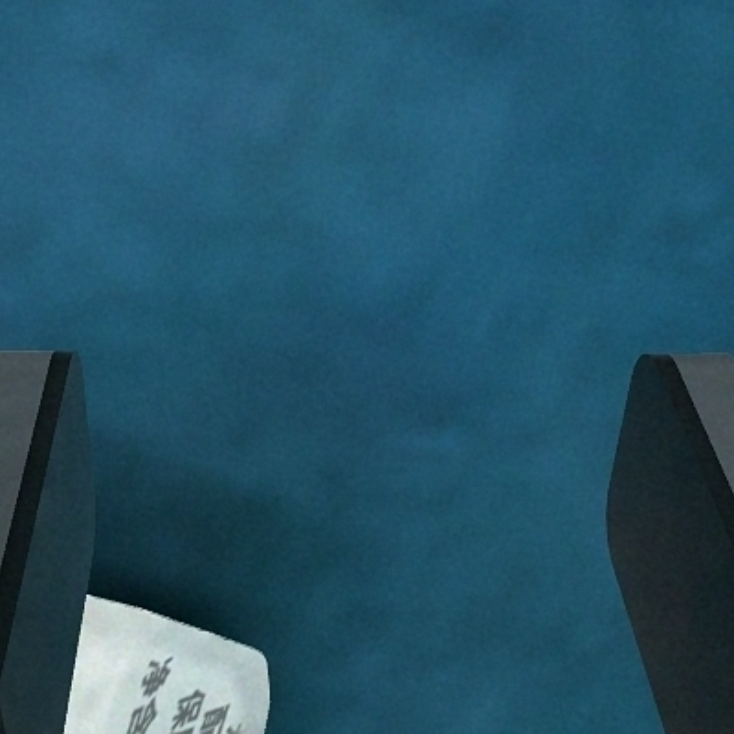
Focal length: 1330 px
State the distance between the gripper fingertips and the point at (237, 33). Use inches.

3.5 inches.

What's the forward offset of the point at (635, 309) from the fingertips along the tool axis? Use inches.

3.7 inches.

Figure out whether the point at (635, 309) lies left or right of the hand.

Right.

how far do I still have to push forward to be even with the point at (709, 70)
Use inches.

3.9 inches.

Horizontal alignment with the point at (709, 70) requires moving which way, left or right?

Right.

